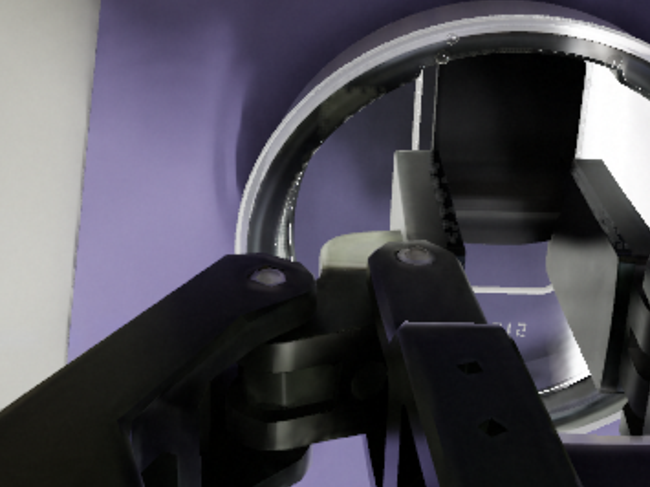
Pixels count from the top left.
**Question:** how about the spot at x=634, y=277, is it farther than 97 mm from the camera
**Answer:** yep

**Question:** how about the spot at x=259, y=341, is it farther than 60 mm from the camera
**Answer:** yep

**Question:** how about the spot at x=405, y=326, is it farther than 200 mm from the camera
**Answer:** nope

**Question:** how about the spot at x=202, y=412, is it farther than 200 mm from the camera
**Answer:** nope

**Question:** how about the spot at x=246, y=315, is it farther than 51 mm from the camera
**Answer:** yep

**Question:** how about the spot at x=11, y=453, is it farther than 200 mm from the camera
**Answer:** nope

